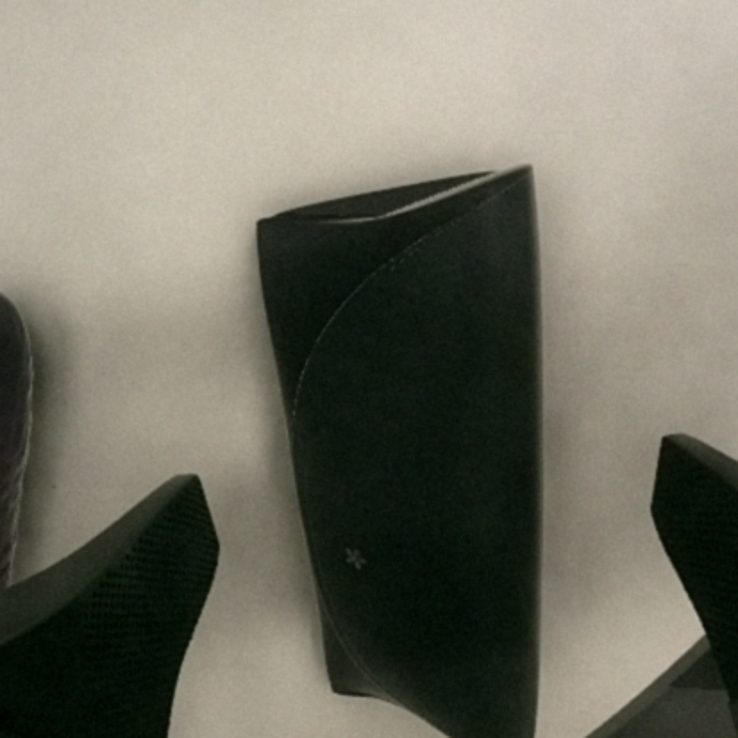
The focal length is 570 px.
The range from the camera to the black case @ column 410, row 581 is 13.2 cm.
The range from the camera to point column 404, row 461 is 12.4 cm.
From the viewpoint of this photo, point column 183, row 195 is 15.4 cm away.
